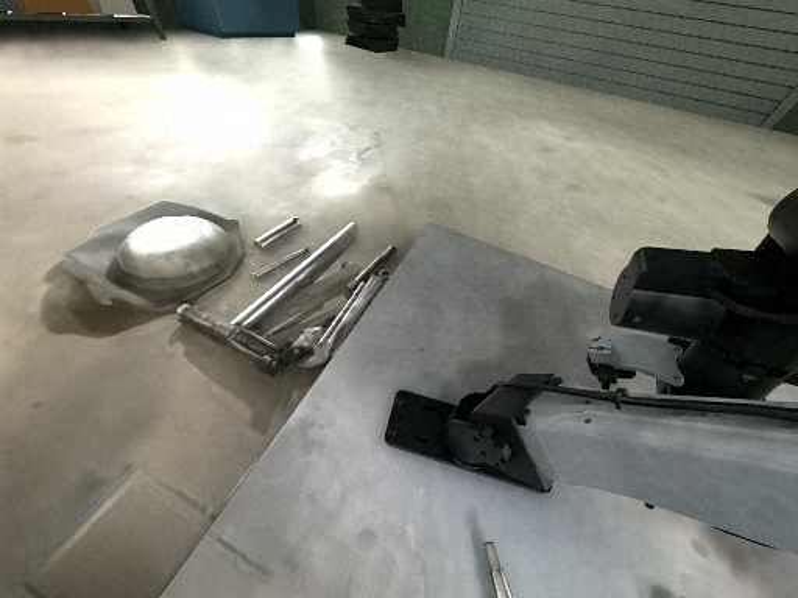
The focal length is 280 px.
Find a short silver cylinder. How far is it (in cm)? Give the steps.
Position in the image: (264, 242)
Opposite edges: (255, 247), (298, 220)
Apparent size = sqrt((298 - 255)^2 + (247 - 220)^2) = 51 px
Actual size ≈ 11.1 cm
Depth = focal length * actual size / apparent size = 280 * 11.1 / 51 = 60.9 cm
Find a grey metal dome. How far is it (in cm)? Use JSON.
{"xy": [156, 240], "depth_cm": 46.9}
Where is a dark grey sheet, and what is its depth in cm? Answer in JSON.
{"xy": [89, 259], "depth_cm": 46.6}
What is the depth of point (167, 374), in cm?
38.1
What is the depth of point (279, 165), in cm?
84.1
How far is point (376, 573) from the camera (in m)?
0.262
